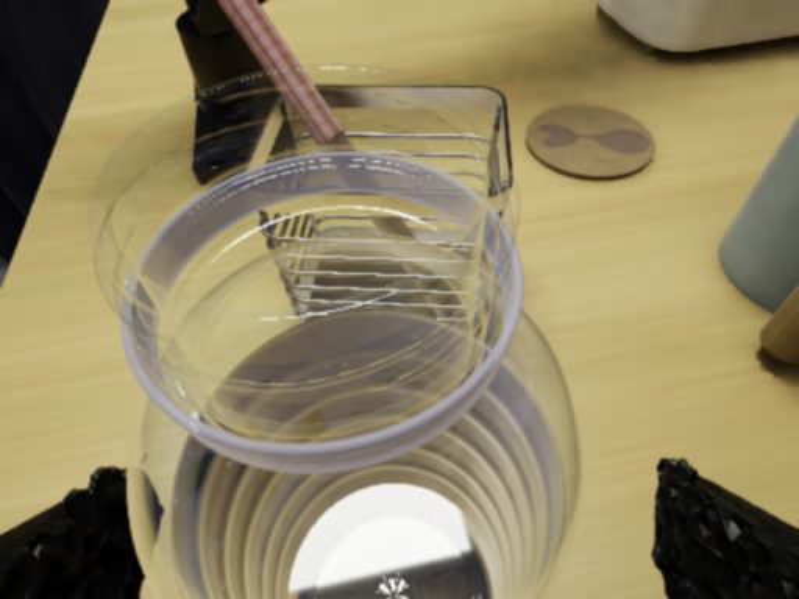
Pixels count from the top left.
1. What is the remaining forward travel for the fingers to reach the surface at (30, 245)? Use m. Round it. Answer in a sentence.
Ignoring sideways offset, the surface at (30, 245) is ahead of the fingertips along the approach axis by 0.24 meters.
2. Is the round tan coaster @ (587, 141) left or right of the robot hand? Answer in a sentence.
To bring the tool in line with the round tan coaster @ (587, 141), nudge it right.
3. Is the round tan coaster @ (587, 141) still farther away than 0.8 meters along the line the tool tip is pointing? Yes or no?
No
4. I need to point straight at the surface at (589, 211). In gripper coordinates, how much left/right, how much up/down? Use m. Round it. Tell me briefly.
Move 0.12 meters to the right and 0.02 meters down.
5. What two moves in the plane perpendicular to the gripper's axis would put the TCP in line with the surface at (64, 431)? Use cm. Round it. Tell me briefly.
It's 16 centimeters to the left and 9 centimeters down.
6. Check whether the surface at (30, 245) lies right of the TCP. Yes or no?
No
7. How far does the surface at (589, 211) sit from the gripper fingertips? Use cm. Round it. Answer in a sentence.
From the end effector fingertips to the surface at (589, 211) it is 29 centimeters.
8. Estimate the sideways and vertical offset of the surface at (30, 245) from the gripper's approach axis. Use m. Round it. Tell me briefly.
Move 0.24 meters to the left and 0.04 meters down.
